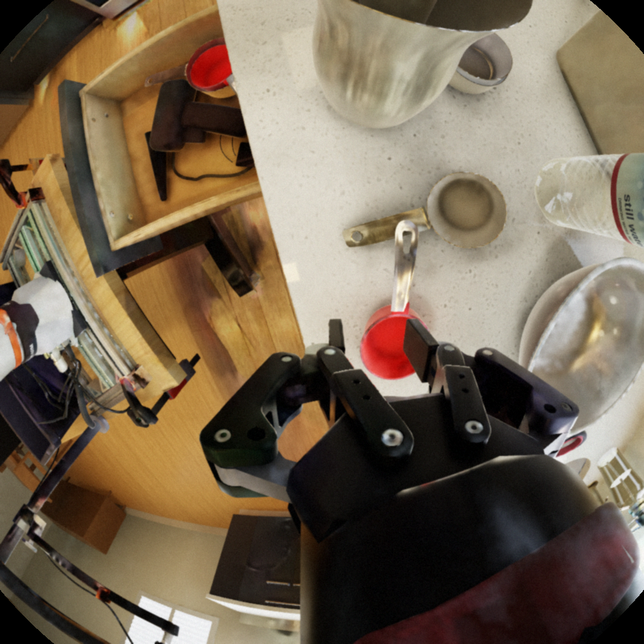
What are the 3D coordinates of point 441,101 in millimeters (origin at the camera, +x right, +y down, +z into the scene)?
(97, -178, 171)

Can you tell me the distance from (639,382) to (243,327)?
1.40 m

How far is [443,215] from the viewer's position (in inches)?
8.35

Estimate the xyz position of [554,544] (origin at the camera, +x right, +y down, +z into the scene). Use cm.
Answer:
(3.2, 3.1, 2.2)

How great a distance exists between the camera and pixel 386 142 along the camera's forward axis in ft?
0.63

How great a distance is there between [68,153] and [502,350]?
0.59m

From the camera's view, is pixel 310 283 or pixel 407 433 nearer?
pixel 407 433

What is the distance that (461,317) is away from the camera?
0.25 meters

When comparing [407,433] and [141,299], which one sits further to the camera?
[141,299]

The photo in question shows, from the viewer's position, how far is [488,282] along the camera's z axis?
233 millimetres

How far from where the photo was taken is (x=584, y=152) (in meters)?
0.16

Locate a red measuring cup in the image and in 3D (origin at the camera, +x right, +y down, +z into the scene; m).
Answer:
(390, 358), at (0.065, 0.034, 0.268)

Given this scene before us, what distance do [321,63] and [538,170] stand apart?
0.683 feet

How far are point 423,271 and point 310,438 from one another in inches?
61.77

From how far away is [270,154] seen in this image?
0.20 meters

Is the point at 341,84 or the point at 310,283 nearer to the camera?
the point at 341,84

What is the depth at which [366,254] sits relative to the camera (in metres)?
0.23

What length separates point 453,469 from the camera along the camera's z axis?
6.5 centimetres
